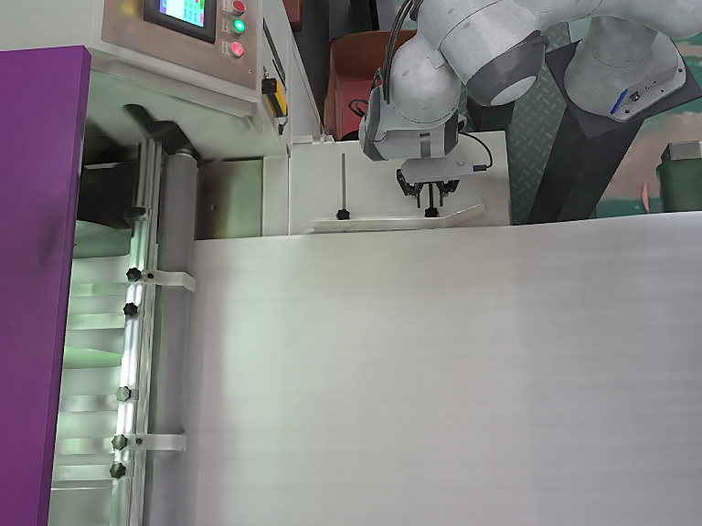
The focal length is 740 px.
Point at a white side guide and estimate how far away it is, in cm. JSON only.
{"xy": [374, 223], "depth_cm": 163.8}
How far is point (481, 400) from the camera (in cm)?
152.8
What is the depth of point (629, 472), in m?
1.44
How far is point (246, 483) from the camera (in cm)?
153.3
